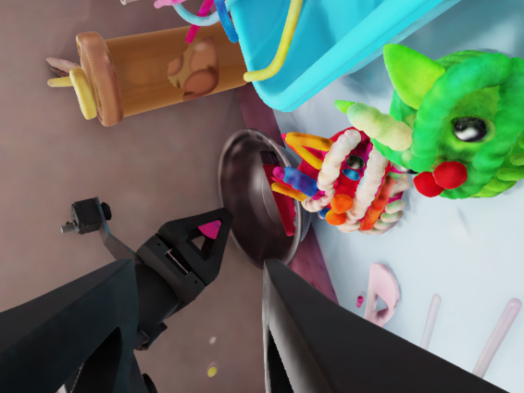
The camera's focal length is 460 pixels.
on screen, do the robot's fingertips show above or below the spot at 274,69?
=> The robot's fingertips appear below the spot at 274,69 in the image.
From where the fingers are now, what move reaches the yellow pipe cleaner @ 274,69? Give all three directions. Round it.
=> Right 3 centimetres / up 1 centimetre / forward 23 centimetres.
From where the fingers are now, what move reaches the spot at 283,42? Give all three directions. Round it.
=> Right 4 centimetres / up 2 centimetres / forward 22 centimetres.
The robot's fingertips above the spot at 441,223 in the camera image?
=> No.
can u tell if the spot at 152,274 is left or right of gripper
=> Left.
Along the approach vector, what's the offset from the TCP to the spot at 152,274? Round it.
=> 26 centimetres.
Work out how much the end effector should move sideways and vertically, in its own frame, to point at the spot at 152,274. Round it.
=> The alignment correction needed for the spot at 152,274 in gripper coordinates is 7 centimetres left and 17 centimetres down.
